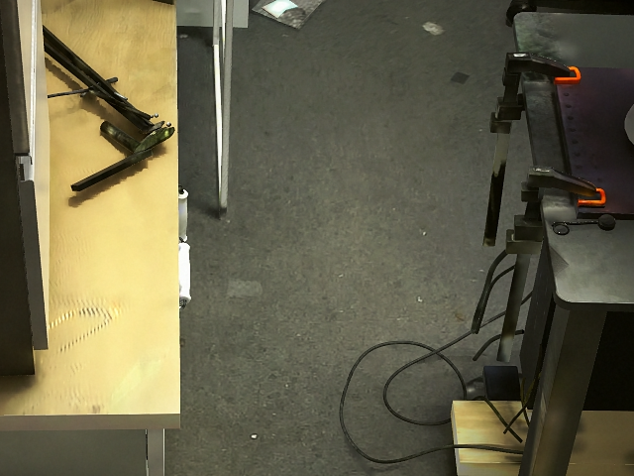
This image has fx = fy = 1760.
**Question:** camera distance: the black tripod at [116, 99] less than point [204, 111]?
**Answer:** yes

**Question:** For this image, determine the depth of point [38, 200]. (Unit: feet)
**Answer:** That's 6.2 feet.

**Question:** How much farther into the scene does point [304, 143] lie than point [44, 128] (feet)?
**Answer:** Close to 5.2 feet.

**Question:** Distance, the black tripod at [116, 99] to point [50, 209] (feet)?
**Answer:** Straight line: 0.7 feet.

**Question:** Of point [60, 18] and point [333, 264], which sits deeper in the scene?
**Answer:** point [333, 264]

**Question:** Give the 3D distance separating point [38, 200] and point [204, 111]. (Unit: feet)
**Answer:** Just about 6.1 feet.

**Question:** What distance separates point [50, 209] from the camera (feet)?
**Answer:** 7.4 feet or so.

